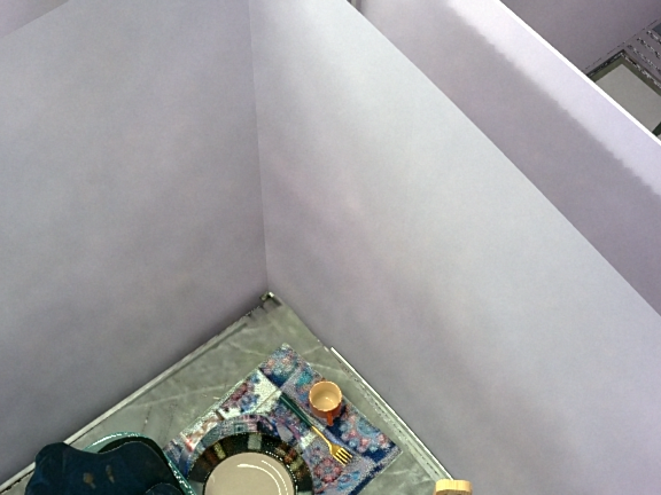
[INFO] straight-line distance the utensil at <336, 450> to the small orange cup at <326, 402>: 0.1m
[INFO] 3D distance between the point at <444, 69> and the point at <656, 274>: 0.4m
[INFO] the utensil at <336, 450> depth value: 2.3m
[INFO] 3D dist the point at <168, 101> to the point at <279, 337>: 0.7m
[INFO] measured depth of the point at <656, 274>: 1.7m
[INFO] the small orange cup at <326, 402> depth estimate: 2.4m
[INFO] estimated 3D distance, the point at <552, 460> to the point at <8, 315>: 0.8m
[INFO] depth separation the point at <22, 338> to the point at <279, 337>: 0.4m
